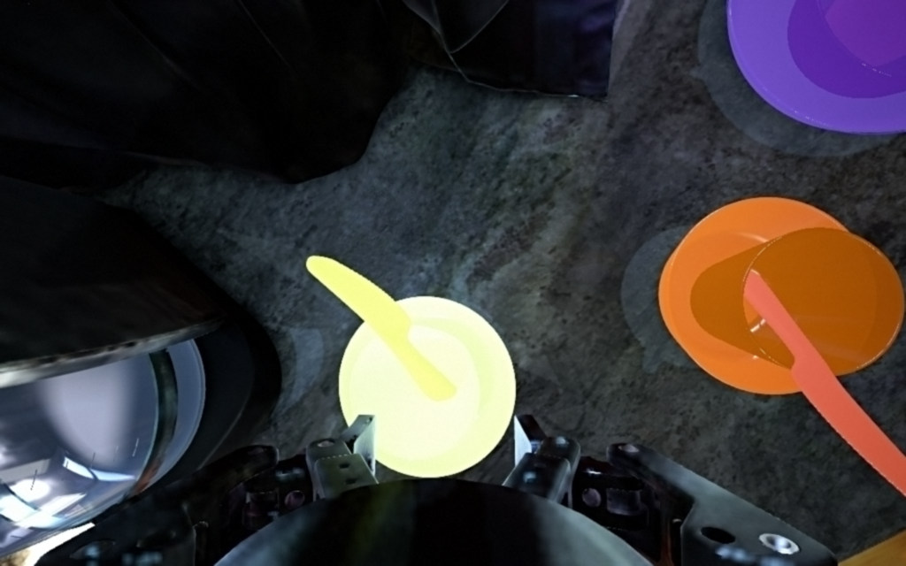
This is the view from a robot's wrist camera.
gripper has to go right for the coral red plastic utensil at x=816, y=376? (Y/N)
=> Y
Quick one: depth of the coral red plastic utensil at x=816, y=376, in centimeters? Reply in plain English.
=> 20.0 cm.
Relative to my gripper, is the yellow plastic utensil at x=362, y=288 on the left or the right? Reply in plain English.
=> Confirmed: left.
The surface at x=353, y=33, left or right of the fingertips, and how much, in centimeters? Reply in plain English.
=> 7.3 cm left, approximately.
Where's the surface at x=49, y=25 relative to you, gripper frame, all three ways, in centimeters? Reply in plain English.
=> 24.4 cm left, 22.7 cm up and 6.2 cm forward from the fingertips.
Are the gripper fingertips closer than 13 cm to the surface at x=195, y=275? (Y/N)
=> N
What's the tool-frame vertical offset between the gripper's line and the coral red plastic utensil at x=816, y=376, in centimeters? Reply in plain English.
=> Offset is 2.1 cm up.
